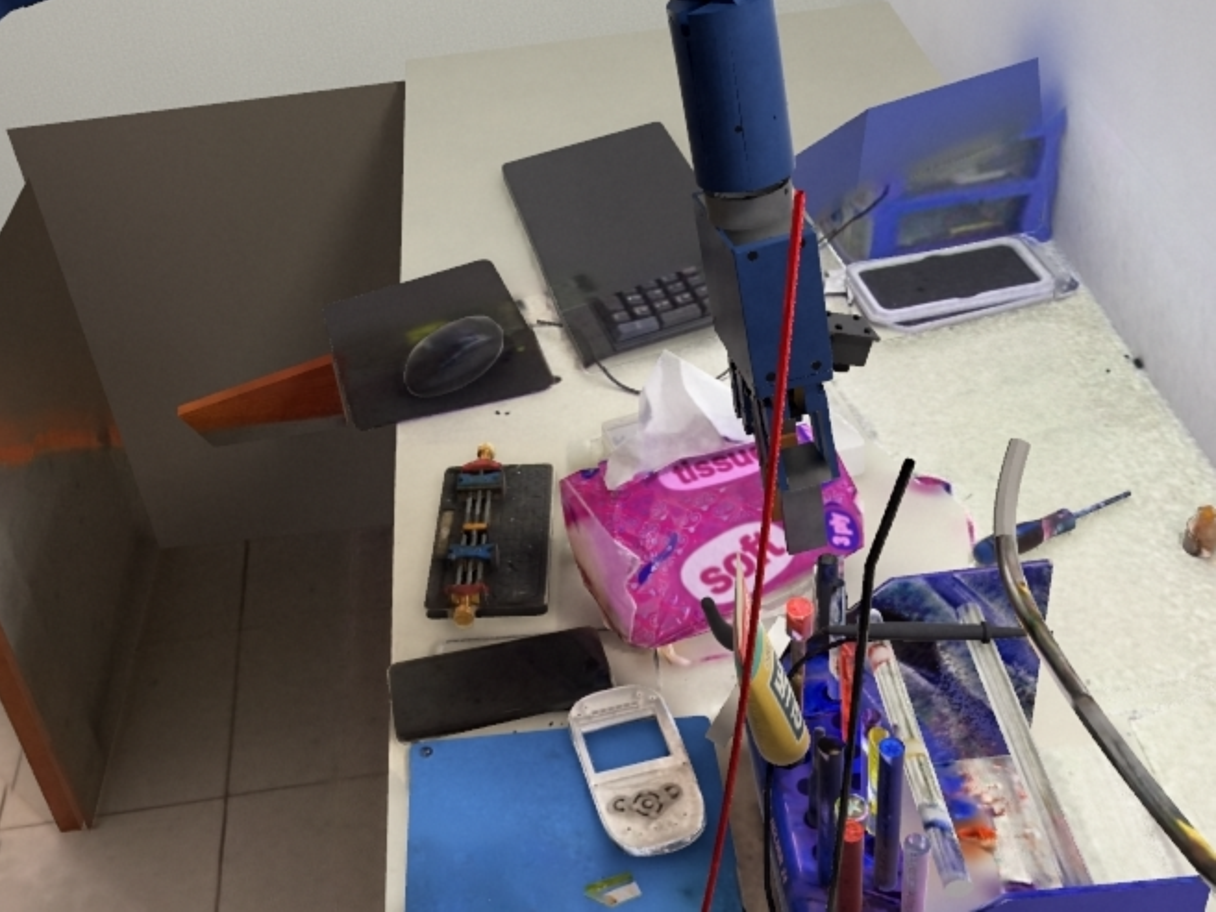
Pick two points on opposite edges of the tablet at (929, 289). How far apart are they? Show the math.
Real size ≈ 18.4 cm
Edges: (853, 305), (1047, 266)
Size in the image = √((1047 - 853)² + (305 - 266)²) = 198 px
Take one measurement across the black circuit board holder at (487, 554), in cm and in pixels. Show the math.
Real size ≈ 9.6 cm
Edges: (435, 529), (551, 547)
Size in the image = √((551 - 435)² + (547 - 529)²) = 117 px
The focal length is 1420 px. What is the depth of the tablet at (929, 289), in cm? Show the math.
Distance from the camera = focal length × real size / size in the image = 1420 × 18.4 / 198 = 132.0 cm
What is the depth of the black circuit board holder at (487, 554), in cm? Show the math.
Distance from the camera = focal length × real size / size in the image = 1420 × 9.6 / 117 = 116.5 cm
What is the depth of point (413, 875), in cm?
87.7
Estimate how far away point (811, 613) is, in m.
0.766
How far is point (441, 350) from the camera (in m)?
1.280
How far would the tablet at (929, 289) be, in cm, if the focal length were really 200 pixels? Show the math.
Distance from the camera = focal length × real size / size in the image = 200 × 18.4 / 198 = 18.6 cm
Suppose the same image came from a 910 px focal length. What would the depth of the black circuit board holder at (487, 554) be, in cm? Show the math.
Distance from the camera = focal length × real size / size in the image = 910 × 9.6 / 117 = 74.7 cm
